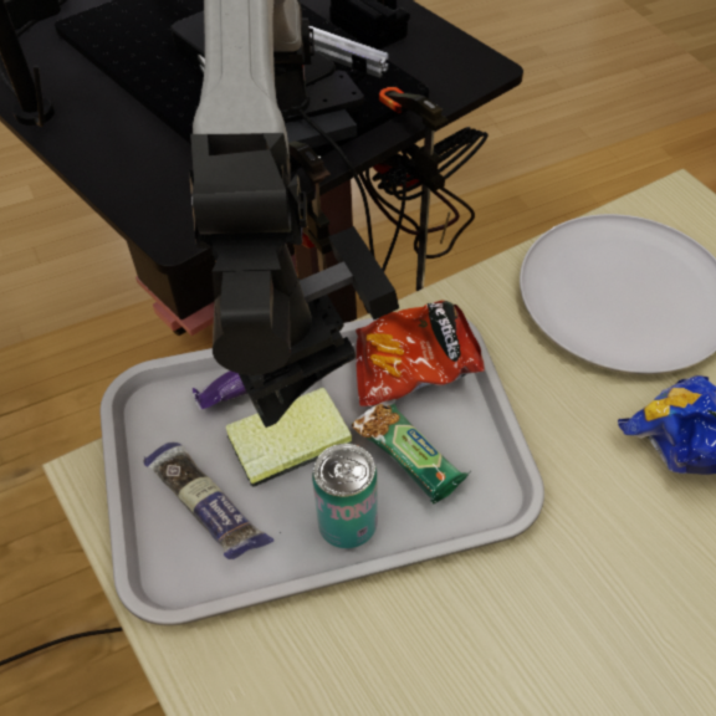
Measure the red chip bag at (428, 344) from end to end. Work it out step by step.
Physical span ≈ 13.1 cm
Edge pixels: (356, 367), (472, 331)
Span in the image = √((472 − 356)² + (367 − 331)²) = 121 px
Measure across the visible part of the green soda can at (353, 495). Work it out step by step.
Physical span ≈ 5.7 cm
Edge pixels: (314, 495), (377, 495)
Span in the image = 377 − 314 = 63 px
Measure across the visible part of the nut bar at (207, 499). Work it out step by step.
Physical span ≈ 3.4 cm
Edge pixels: (192, 514), (219, 488)
Span in the image = √((219 − 192)² + (514 − 488)²) = 37 px
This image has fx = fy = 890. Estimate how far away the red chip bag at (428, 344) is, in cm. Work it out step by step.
Depth = focal length × physical span ÷ span in the image = 890 × 13.1 ÷ 121 = 96.4 cm
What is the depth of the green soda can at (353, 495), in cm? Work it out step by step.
Depth = focal length × physical span ÷ span in the image = 890 × 5.7 ÷ 63 = 80.5 cm
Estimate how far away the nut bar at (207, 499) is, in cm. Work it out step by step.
Depth = focal length × physical span ÷ span in the image = 890 × 3.4 ÷ 37 = 81.8 cm
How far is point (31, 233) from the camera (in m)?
2.109
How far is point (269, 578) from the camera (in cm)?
82.7
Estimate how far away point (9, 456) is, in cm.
171.7
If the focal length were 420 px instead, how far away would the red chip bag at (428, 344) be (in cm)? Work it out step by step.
Depth = focal length × physical span ÷ span in the image = 420 × 13.1 ÷ 121 = 45.5 cm
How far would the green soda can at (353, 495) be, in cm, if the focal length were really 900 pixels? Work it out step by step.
Depth = focal length × physical span ÷ span in the image = 900 × 5.7 ÷ 63 = 81.4 cm
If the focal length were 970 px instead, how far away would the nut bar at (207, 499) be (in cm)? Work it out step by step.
Depth = focal length × physical span ÷ span in the image = 970 × 3.4 ÷ 37 = 89.1 cm
